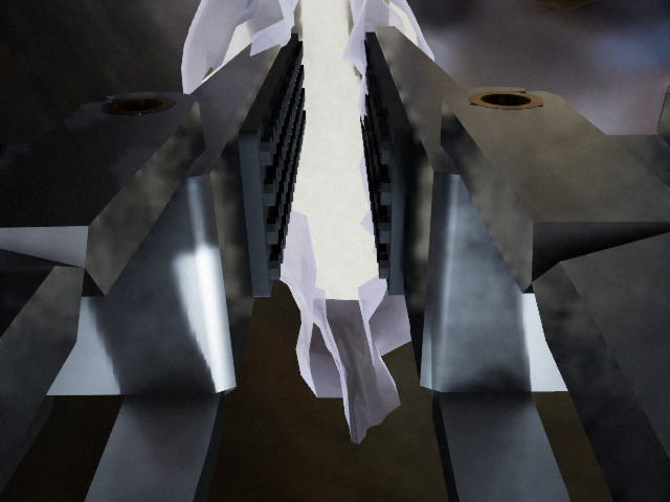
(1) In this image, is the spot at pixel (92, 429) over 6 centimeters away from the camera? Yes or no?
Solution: Yes
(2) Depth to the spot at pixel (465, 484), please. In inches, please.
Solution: 1.9 inches
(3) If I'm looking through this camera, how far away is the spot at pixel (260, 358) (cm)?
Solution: 19.9 centimeters
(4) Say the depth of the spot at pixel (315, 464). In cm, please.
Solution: 17.2 centimeters
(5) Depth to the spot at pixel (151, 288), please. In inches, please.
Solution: 2.0 inches
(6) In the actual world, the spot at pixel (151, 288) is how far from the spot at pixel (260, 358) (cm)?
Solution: 15.1 centimeters
